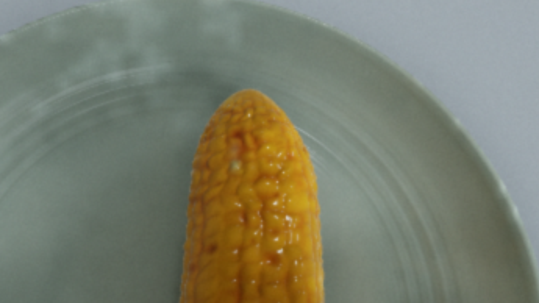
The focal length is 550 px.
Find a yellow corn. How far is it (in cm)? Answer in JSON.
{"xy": [255, 286], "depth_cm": 12.5}
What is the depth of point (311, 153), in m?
0.183
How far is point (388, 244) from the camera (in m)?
0.170
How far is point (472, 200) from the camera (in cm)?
15.9
